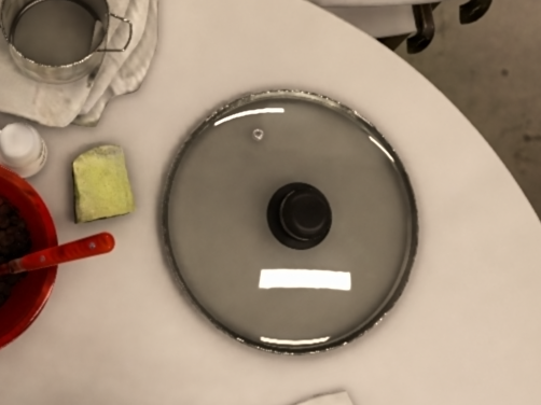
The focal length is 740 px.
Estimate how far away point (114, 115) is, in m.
0.700
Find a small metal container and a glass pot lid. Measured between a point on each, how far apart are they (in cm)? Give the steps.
Small metal container: at (64, 5), depth ~ 70.5 cm
Glass pot lid: at (291, 195), depth ~ 64.7 cm
Offset across the image ~ 27.1 cm
Depth offset = 70.5 - 64.7 = 5.8 cm
Straight-line distance = sqrt(offset across the image**2 + depth offset**2) = sqrt(27.1**2 + 5.8**2) = 27.7 cm
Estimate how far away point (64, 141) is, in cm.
68.9
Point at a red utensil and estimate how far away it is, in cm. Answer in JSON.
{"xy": [68, 254], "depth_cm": 58.9}
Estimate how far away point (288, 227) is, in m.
0.641
